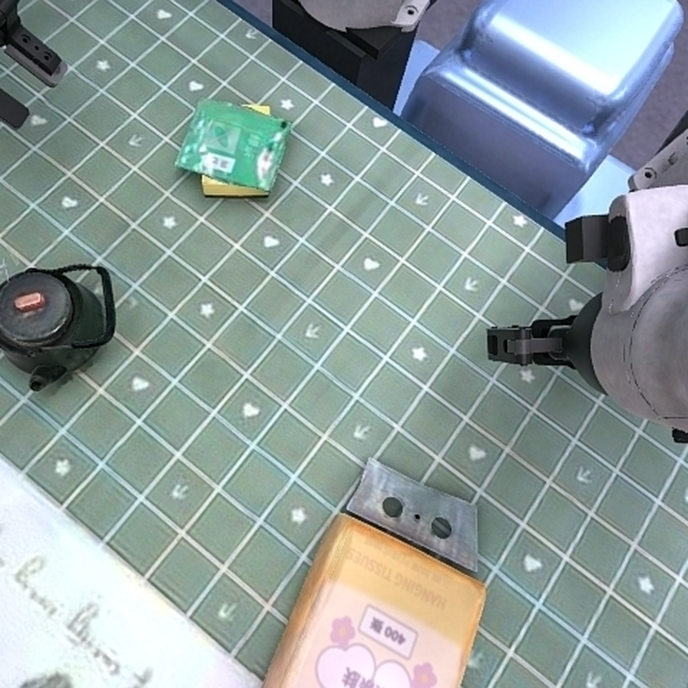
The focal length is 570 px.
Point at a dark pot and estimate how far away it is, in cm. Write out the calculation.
Location: (40, 360)
Endpoints: (0, 348), (111, 285)
Apparent size = √((111 - 0)² + (348 - 285)²) = 128 px
True size ≈ 10.5 cm
Depth = focal length × true size / apparent size = 570 × 10.5 / 128 = 46.8 cm
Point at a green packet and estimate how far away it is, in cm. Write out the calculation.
Location: (258, 142)
Endpoints: (187, 129), (280, 159)
Apparent size = √((280 - 187)² + (159 - 129)²) = 98 px
True size ≈ 10.4 cm
Depth = focal length × true size / apparent size = 570 × 10.4 / 98 = 60.5 cm
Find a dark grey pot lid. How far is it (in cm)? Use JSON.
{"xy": [49, 301], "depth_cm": 47.9}
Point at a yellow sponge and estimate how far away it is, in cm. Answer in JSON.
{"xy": [209, 184], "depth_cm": 58.3}
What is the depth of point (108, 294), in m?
0.49
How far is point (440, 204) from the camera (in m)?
0.63
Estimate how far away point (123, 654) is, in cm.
47.4
